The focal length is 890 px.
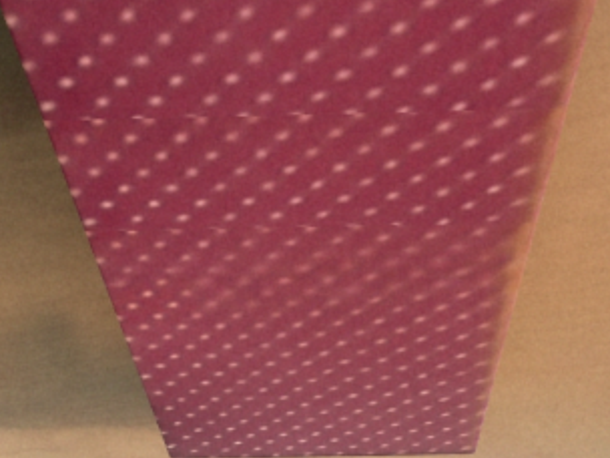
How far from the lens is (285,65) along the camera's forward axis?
0.104m

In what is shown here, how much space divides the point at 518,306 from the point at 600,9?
8.4 centimetres

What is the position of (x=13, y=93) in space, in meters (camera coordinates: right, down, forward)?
(-0.048, -0.022, 0.146)

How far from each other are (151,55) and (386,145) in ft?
0.107

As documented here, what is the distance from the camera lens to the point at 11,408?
0.239 m

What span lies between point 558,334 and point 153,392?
96 mm

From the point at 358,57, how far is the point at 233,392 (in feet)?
0.288

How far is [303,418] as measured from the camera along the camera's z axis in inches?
7.12

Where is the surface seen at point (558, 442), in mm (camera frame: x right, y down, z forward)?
(73, 61, 257)

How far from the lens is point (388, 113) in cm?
11.1

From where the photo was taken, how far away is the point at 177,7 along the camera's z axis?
0.097 meters

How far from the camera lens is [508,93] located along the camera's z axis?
108 millimetres

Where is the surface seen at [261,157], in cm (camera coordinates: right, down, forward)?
(-0.6, -0.9, 11.7)

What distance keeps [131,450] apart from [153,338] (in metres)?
0.117

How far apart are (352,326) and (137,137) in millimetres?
56

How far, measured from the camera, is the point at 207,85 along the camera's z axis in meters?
0.107

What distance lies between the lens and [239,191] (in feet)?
0.404

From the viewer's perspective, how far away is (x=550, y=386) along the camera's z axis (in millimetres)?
230
